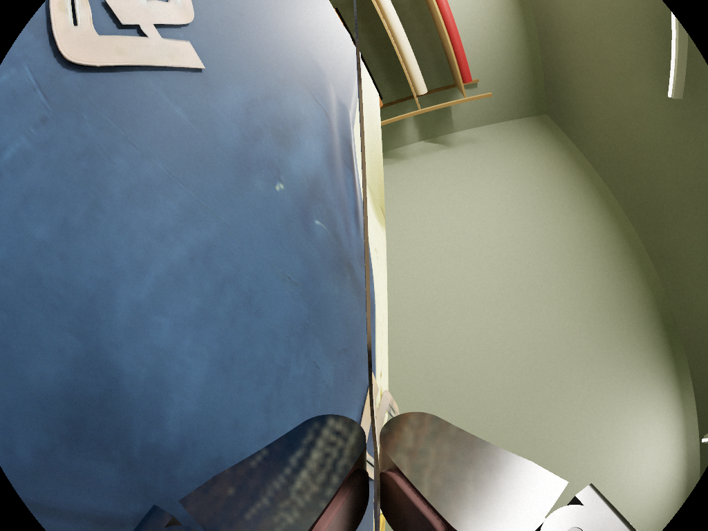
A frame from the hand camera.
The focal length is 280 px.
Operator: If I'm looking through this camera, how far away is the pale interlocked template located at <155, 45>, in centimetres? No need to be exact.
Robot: Approximately 9cm.
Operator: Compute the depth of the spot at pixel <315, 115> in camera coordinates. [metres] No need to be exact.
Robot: 0.28m or so.
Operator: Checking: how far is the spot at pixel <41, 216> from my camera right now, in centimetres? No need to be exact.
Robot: The depth is 5cm.
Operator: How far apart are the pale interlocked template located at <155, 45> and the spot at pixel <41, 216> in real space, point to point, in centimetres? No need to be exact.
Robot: Estimated: 11cm.
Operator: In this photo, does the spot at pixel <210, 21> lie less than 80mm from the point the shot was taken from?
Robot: no
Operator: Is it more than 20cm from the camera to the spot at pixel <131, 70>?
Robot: no
